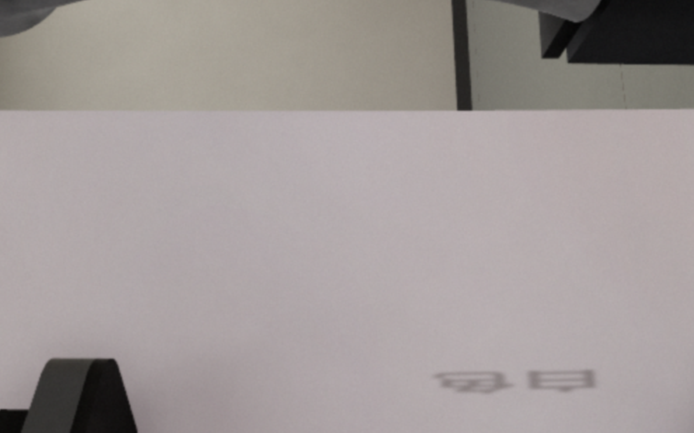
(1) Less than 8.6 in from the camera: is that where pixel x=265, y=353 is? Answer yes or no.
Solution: Yes
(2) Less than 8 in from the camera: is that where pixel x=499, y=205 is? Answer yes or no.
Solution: Yes
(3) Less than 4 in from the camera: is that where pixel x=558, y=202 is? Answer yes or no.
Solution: No
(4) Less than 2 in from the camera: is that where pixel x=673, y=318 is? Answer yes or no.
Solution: No
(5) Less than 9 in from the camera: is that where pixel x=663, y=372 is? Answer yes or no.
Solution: Yes
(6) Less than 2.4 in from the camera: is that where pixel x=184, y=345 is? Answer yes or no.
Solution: No
